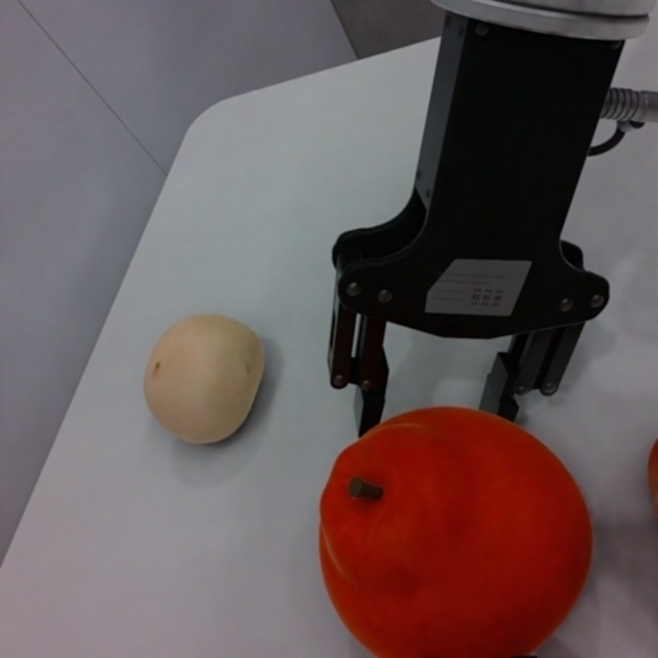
Is the red orange round fruit located at (434, 521) less than 11 cm from the camera? (Y/N) N
depth from camera for the beige round food located at (213, 349)
(in centimeters) 29.2
How far does pixel (229, 545) lie from the point of view of this shot in centimeters? 28.8
Which is the more distant of pixel (121, 162) and pixel (439, 530)? pixel (121, 162)
Which of pixel (123, 80) and pixel (193, 28) is the camera farther from? pixel (193, 28)
